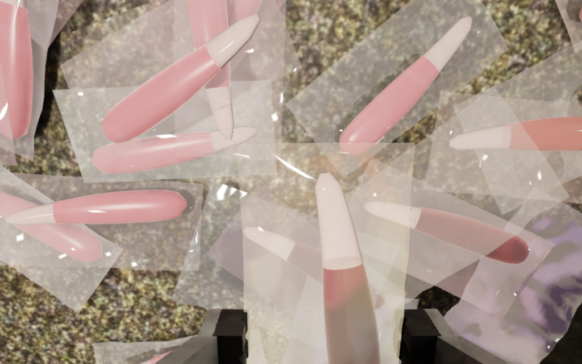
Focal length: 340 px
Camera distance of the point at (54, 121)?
Approximately 0.208 metres.

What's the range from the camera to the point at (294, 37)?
Roughly 0.197 metres.

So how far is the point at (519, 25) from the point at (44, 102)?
Roughly 0.282 metres.

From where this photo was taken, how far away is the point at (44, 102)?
Depth: 0.206 metres.

